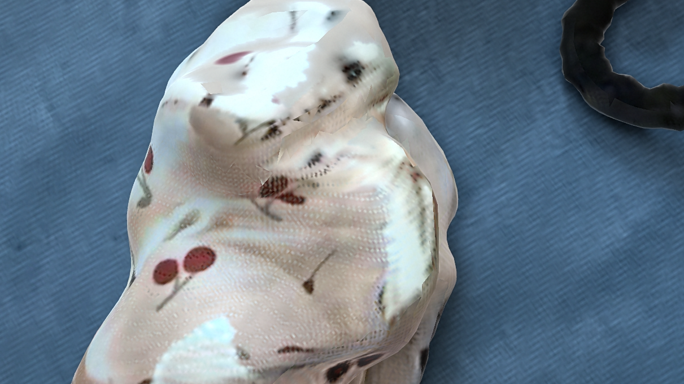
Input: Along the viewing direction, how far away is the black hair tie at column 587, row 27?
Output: about 17.8 cm
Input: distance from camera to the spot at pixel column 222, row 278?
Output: about 11.8 cm
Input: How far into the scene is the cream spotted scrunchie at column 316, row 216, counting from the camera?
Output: about 11.8 cm
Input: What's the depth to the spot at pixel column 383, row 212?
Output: about 11.8 cm
